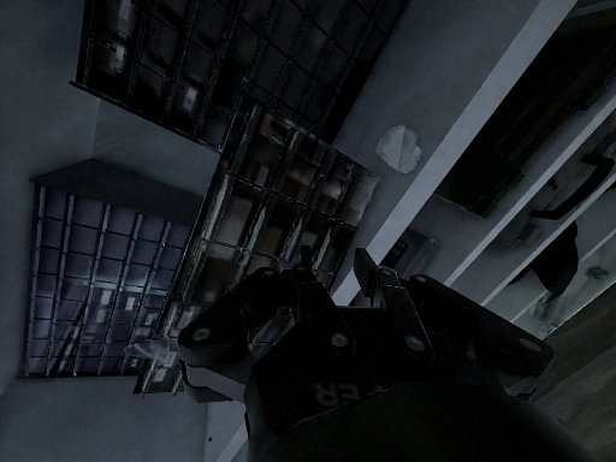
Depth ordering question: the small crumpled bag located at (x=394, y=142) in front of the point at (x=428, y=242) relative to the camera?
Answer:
Yes
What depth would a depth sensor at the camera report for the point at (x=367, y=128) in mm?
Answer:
345
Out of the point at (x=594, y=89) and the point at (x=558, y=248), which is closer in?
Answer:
point at (x=594, y=89)
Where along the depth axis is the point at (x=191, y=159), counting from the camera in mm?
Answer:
521
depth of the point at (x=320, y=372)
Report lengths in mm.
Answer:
64
